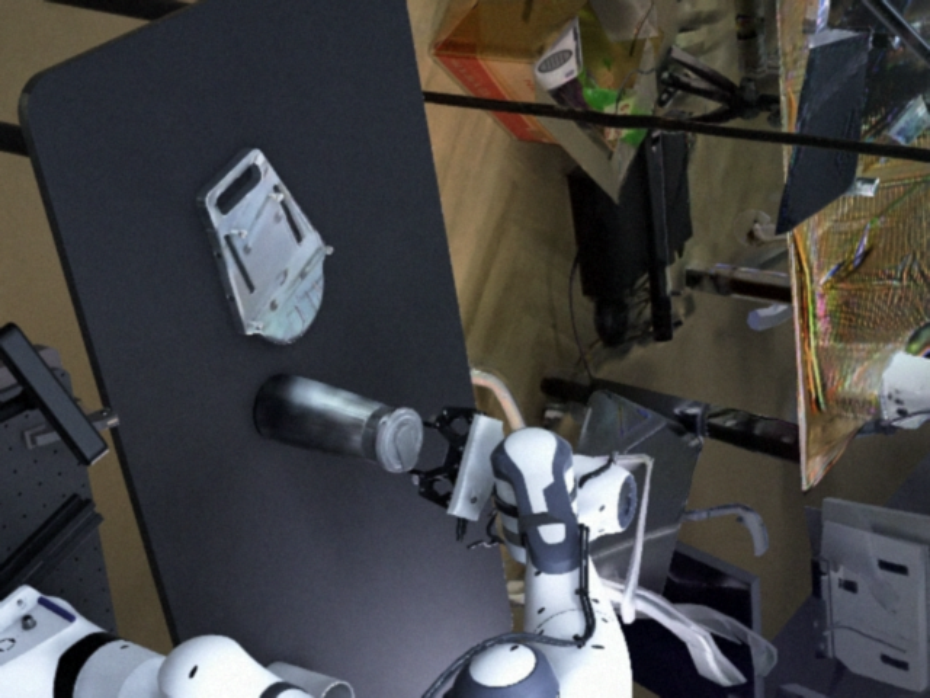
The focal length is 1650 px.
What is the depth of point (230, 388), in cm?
225.0
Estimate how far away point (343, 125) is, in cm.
233.8
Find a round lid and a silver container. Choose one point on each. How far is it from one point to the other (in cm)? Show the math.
Round lid: pixel (398, 434), depth ~ 217.3 cm
Silver container: pixel (304, 423), depth ~ 223.7 cm
Offset in the image plane ~ 13.1 cm
Depth offset = 223.7 - 217.3 = 6.4 cm
Total distance = sqrt(offset in the image plane**2 + depth offset**2) = sqrt(13.1**2 + 6.4**2) = 14.6 cm
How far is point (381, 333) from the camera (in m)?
2.488
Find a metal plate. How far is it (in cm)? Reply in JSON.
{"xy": [266, 246], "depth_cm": 222.9}
